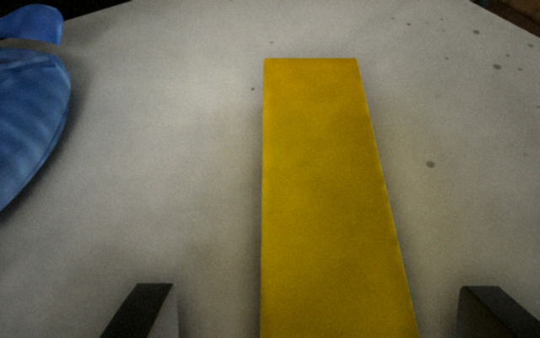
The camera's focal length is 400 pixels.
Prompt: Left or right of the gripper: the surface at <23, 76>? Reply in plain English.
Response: To reach the surface at <23, 76>, the hand has to go left.

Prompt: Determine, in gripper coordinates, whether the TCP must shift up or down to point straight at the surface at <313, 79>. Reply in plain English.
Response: In the gripper's own frame, pointing straight at the surface at <313, 79> requires the gripper to move up.

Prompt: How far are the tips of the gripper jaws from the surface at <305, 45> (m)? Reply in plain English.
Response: Straight-line range from the fingertips to the surface at <305, 45>: 0.107 metres.

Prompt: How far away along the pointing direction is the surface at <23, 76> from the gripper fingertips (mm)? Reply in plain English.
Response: Projected onto the approach axis, the distance from the fingertips to the surface at <23, 76> comes to 44 millimetres.

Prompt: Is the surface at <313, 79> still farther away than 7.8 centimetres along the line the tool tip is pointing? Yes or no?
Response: no

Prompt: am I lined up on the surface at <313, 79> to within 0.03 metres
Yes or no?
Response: no

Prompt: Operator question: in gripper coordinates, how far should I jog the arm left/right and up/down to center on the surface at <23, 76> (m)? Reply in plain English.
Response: Aligning the claw with the surface at <23, 76> in the end effector's frame takes 0.080 metres left and 0.050 metres up.

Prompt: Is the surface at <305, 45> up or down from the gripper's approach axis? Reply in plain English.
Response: In the gripper frame, the vertical direction toward the surface at <305, 45> is up.

